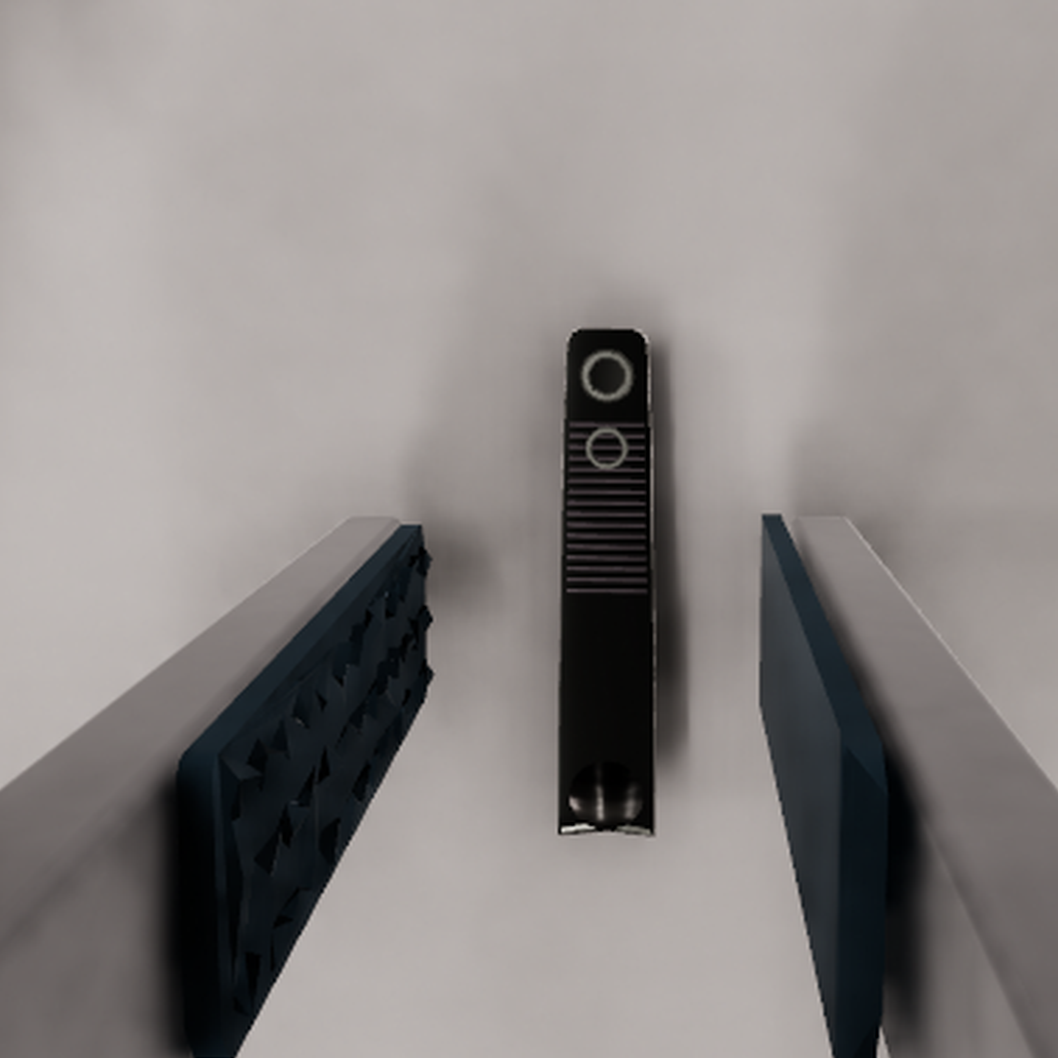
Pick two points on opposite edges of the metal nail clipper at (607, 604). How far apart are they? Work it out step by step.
Actual span ≈ 5.3 cm
Edge pixels: (607, 329), (607, 831)
Apparent span = 831 - 329 = 502 px
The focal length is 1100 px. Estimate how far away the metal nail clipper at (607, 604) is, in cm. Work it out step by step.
Depth = focal length * actual span / apparent span = 1100 * 5.3 / 502 = 11.6 cm
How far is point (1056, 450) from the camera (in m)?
0.122
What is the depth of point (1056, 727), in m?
0.130
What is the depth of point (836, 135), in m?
0.113
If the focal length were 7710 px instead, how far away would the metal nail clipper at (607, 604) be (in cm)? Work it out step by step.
Depth = focal length * actual span / apparent span = 7710 * 5.3 / 502 = 81.4 cm
